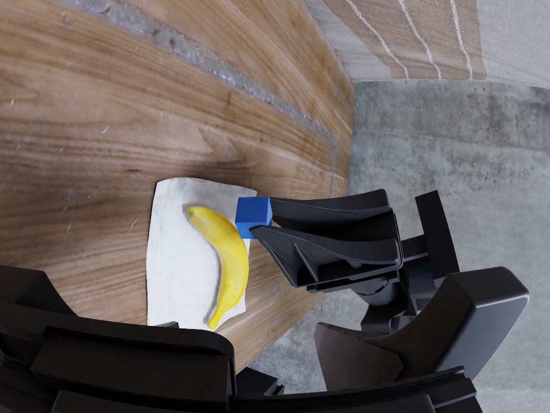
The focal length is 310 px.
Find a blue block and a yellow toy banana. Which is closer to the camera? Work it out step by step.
Blue block: at (261, 211), depth: about 24.1 cm
Yellow toy banana: at (232, 276), depth: about 37.8 cm
Comparison: 24.1 < 37.8
Answer: blue block
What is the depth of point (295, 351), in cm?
111.0
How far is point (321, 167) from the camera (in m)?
0.747
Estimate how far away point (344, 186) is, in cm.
100.3
